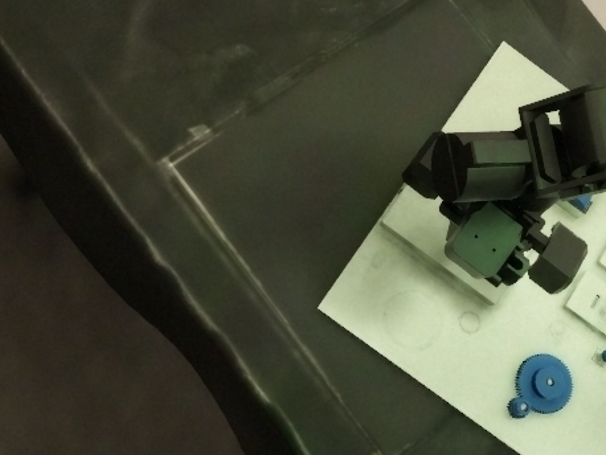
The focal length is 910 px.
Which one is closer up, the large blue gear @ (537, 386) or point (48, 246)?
large blue gear @ (537, 386)

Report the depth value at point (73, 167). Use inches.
37.6

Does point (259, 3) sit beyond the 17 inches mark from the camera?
yes

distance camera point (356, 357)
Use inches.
36.7

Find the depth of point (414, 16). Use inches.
40.9

